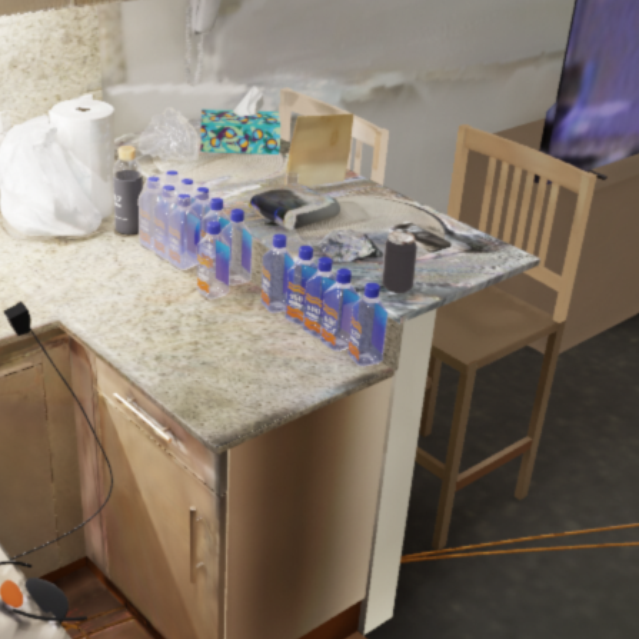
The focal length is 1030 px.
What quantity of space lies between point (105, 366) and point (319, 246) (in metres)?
0.56

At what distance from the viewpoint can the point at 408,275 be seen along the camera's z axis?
219.5cm

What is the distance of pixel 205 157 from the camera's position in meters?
2.83

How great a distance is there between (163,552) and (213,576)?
0.659 feet

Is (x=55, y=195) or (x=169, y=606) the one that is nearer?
(x=169, y=606)

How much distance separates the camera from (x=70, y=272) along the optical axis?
247.0 centimetres

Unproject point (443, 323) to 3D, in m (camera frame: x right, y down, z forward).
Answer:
(0.338, 0.012, 2.813)

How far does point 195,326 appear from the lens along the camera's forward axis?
2286 millimetres

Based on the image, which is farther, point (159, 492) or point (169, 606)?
point (169, 606)

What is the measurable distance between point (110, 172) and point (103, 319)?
57.5 centimetres

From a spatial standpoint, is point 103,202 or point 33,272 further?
point 103,202

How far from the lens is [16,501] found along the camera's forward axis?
95.92 inches

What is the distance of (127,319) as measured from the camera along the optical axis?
2294mm

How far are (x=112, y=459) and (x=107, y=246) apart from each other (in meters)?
0.57

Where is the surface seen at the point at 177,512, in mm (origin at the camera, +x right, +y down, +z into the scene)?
(-303, 413, 2183)

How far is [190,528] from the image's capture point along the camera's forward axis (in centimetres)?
209.4

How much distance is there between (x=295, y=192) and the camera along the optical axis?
100.01 inches
